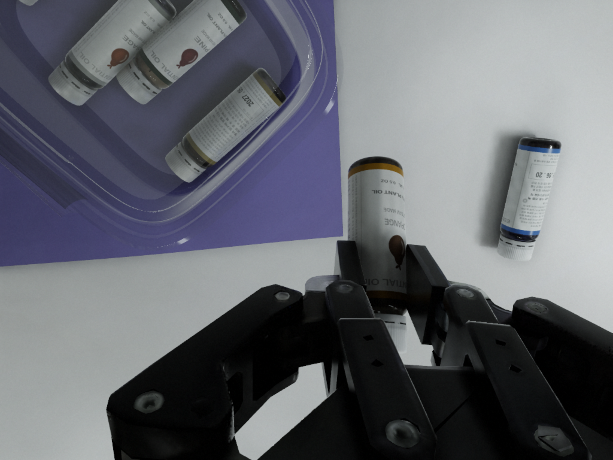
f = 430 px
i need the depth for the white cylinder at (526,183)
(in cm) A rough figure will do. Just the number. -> 27
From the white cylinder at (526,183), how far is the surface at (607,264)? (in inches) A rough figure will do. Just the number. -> 4
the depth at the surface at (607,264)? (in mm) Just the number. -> 310
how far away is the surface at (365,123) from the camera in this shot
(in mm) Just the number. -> 274
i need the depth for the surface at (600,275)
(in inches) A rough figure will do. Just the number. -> 12
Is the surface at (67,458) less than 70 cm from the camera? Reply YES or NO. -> YES
